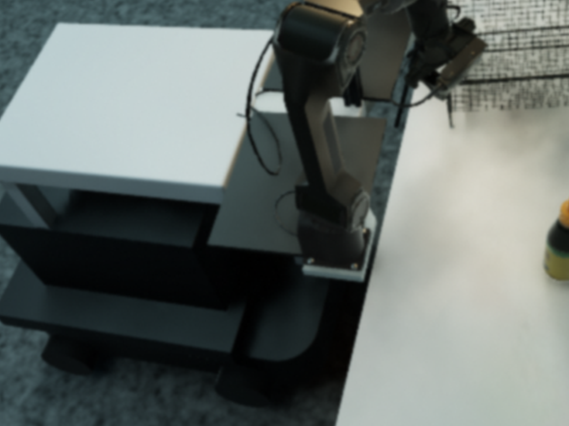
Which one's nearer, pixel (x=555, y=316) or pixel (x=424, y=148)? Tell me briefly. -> Pixel (x=555, y=316) sits closer.
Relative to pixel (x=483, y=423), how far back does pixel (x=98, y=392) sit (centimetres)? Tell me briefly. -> Approximately 99 cm.
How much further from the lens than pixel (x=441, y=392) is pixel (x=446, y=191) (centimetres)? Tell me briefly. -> Roughly 19 cm farther from the camera.
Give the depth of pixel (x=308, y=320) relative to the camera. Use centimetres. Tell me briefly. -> Approximately 180 cm.
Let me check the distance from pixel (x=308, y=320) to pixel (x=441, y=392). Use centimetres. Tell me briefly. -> Estimated: 75 cm.
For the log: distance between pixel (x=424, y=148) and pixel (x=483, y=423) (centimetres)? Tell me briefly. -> Estimated: 49 cm.
